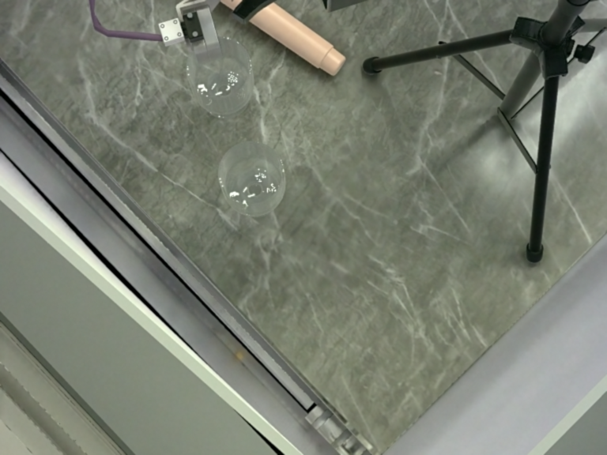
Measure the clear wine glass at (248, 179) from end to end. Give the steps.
Physical size ≈ 6.7 cm
Edge pixels: (219, 179), (285, 179)
Apparent size = 285 − 219 = 66 px
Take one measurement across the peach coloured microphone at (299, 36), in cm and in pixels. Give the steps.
Physical size ≈ 3.0 cm
Edge pixels: (291, 49), (307, 26)
Apparent size = √((307 − 291)² + (49 − 26)²) = 28 px
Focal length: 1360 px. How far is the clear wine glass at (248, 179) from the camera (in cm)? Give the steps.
Depth = focal length × physical size / apparent size = 1360 × 6.7 / 66 = 138.1 cm
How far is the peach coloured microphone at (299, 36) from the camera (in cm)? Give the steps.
Depth = focal length × physical size / apparent size = 1360 × 3.0 / 28 = 145.7 cm
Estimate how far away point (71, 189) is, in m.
1.54
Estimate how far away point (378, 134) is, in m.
1.51
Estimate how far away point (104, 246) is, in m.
1.53
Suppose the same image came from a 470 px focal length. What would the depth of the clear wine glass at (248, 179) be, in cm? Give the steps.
Depth = focal length × physical size / apparent size = 470 × 6.7 / 66 = 47.7 cm
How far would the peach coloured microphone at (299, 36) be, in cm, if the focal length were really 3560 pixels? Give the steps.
Depth = focal length × physical size / apparent size = 3560 × 3.0 / 28 = 381.4 cm
